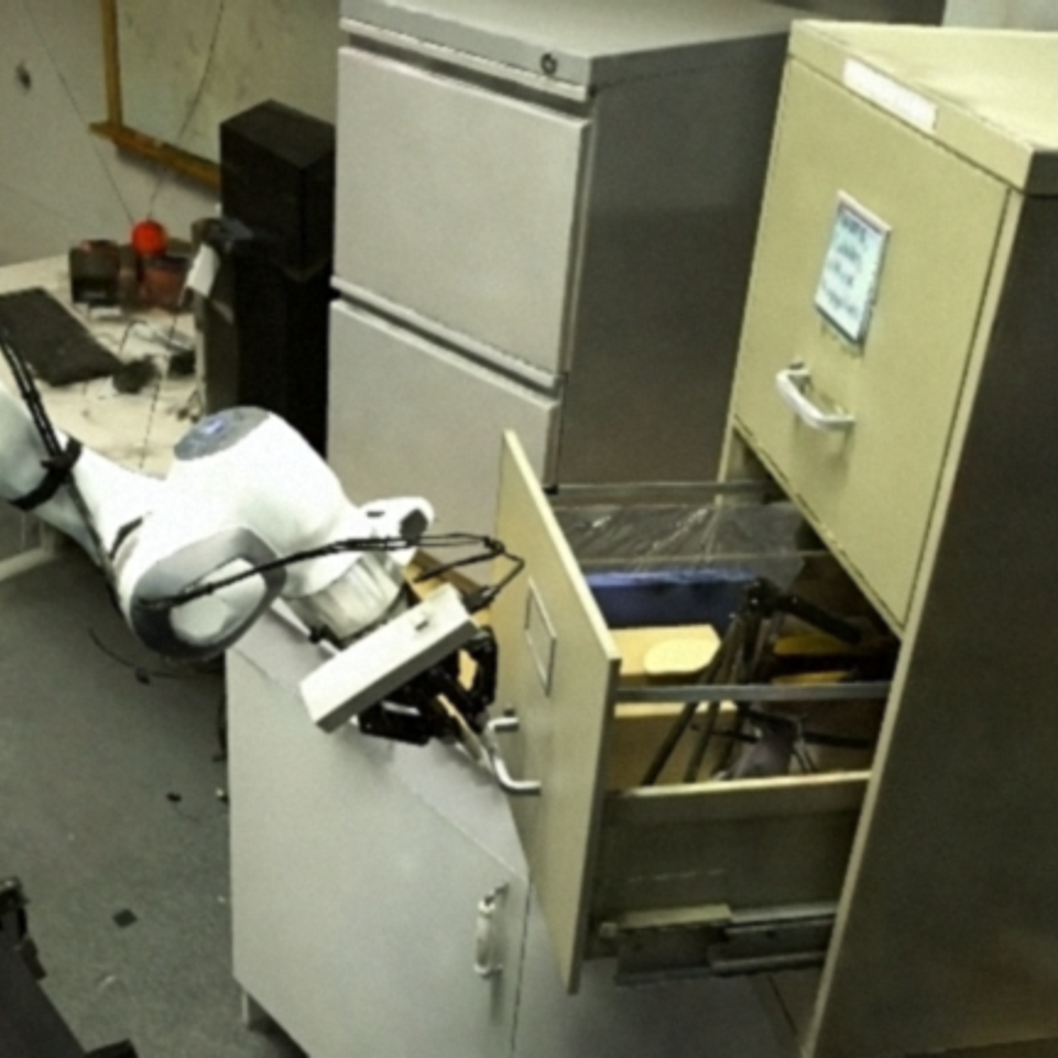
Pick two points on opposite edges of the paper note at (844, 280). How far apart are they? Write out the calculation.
True span ≈ 7.7 cm
Endpoints: (833, 327), (860, 223)
Span in pixels = √((860 - 833)² + (327 - 223)²) = 107 px
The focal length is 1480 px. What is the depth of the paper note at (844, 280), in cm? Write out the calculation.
Depth = focal length × true span / span in pixels = 1480 × 7.7 / 107 = 106.5 cm
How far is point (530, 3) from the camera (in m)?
1.668
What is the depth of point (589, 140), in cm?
148.3
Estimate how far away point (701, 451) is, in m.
1.870
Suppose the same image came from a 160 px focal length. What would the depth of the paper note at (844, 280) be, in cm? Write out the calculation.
Depth = focal length × true span / span in pixels = 160 × 7.7 / 107 = 11.5 cm
